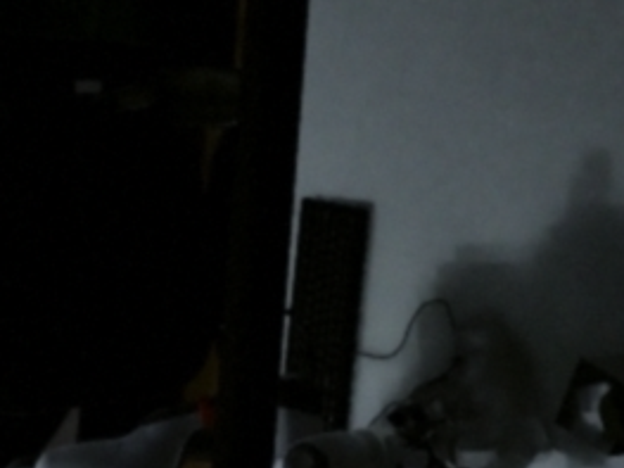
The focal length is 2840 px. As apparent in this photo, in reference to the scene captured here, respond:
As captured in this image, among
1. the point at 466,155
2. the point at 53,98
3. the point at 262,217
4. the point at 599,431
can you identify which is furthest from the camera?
the point at 53,98

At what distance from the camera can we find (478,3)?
431.4 cm

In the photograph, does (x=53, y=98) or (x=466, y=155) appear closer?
(x=466, y=155)

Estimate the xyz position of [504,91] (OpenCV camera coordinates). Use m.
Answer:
(0.290, -0.215, 4.283)

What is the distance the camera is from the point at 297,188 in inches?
179.20

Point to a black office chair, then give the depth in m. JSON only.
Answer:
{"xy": [13, 260], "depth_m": 4.768}

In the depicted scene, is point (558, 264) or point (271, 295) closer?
point (271, 295)

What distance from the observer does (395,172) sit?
442.1cm

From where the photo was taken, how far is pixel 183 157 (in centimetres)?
503.5

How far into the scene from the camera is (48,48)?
5350mm

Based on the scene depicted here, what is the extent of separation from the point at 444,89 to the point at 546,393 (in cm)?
49.7

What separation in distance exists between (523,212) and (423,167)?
0.203 m

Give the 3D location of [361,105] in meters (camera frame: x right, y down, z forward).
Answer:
(0.078, -0.201, 4.464)

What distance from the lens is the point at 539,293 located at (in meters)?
4.242

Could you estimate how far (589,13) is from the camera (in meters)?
4.180

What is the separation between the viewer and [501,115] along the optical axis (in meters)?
4.286

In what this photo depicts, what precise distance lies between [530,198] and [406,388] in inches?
14.86

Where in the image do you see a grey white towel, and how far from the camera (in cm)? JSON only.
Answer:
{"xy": [482, 426], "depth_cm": 421.7}

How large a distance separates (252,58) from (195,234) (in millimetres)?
1767
